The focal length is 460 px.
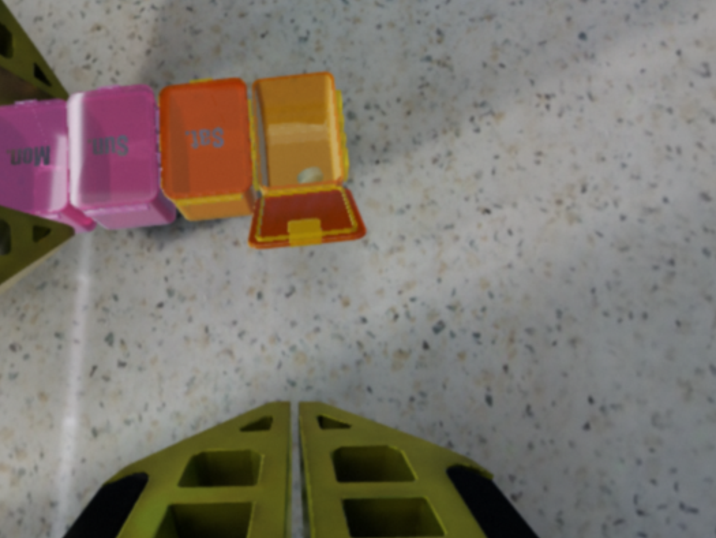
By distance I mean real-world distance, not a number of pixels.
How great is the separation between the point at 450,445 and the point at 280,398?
0.057 meters

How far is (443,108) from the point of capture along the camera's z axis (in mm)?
182

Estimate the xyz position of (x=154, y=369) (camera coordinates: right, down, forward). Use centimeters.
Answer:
(-7.1, 3.6, 14.7)

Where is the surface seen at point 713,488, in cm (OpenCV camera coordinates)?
(10.7, 7.0, 15.3)

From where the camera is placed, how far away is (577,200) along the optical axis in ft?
0.579

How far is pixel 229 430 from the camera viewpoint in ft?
0.240

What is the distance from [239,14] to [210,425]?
0.512 ft

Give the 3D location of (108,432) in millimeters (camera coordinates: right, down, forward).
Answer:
(-85, 56, 140)

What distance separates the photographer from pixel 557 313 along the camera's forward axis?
165 millimetres

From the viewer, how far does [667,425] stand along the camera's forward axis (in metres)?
0.158

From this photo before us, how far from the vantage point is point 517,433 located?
152 millimetres

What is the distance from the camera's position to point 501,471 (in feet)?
0.488

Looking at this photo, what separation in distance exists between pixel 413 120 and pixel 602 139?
0.066 m

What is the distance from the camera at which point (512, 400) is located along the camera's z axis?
0.155 m

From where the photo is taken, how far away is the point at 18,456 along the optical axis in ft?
0.441
